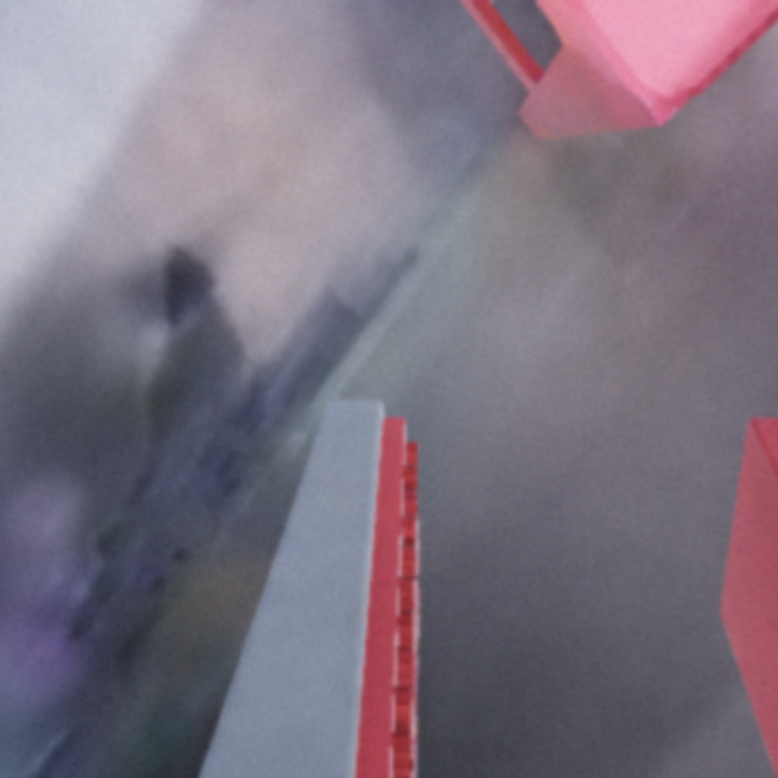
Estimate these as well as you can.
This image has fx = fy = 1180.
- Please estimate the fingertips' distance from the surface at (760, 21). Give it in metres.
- Estimated at 0.439 metres.
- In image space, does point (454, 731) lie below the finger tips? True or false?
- True.
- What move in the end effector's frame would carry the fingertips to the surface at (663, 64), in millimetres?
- Using the gripper's own axes, the move from the fingertips to the surface at (663, 64) is 83 millimetres to the right, 48 millimetres down and 419 millimetres forward.
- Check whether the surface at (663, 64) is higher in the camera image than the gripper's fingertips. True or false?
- True.
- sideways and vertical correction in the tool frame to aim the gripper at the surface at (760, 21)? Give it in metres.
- To line the gripper up with the surface at (760, 21) in its own frame, it should move 0.122 metres to the right and 0.031 metres down.
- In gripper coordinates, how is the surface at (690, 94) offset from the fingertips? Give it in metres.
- The fingertips will meet the surface at (690, 94) after a gripper-frame move of 0.096 metres to the right, 0.061 metres down and 0.421 metres forward.
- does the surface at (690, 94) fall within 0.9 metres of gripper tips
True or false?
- True.
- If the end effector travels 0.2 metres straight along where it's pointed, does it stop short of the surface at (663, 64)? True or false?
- True.
